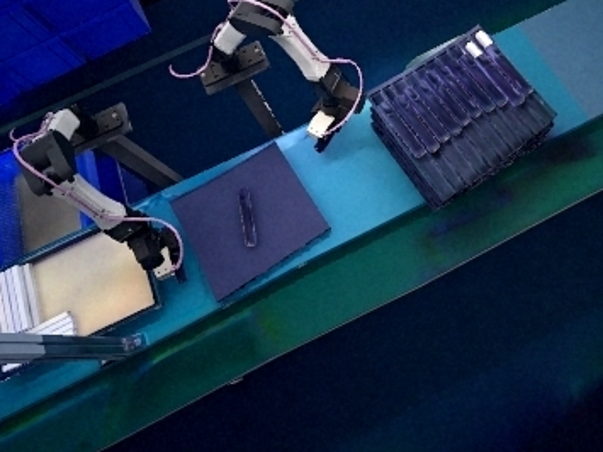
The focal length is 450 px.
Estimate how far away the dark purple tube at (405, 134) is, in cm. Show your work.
Actual span ~ 18.0 cm
Edges: (381, 103), (422, 155)
Span in pixels = sqrt((422 - 381)**2 + (155 - 103)**2) = 66 px
Depth = focal length * actual span / span in pixels = 450 * 18.0 / 66 = 122.7 cm
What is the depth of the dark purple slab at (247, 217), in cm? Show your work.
Actual span ~ 38.0 cm
Edges: (193, 252), (302, 183)
Span in pixels = sqrt((302 - 193)**2 + (252 - 183)**2) = 129 px
Depth = focal length * actual span / span in pixels = 450 * 38.0 / 129 = 132.6 cm
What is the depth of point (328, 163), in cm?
143.9
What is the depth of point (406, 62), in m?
2.49
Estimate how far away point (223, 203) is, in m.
1.39
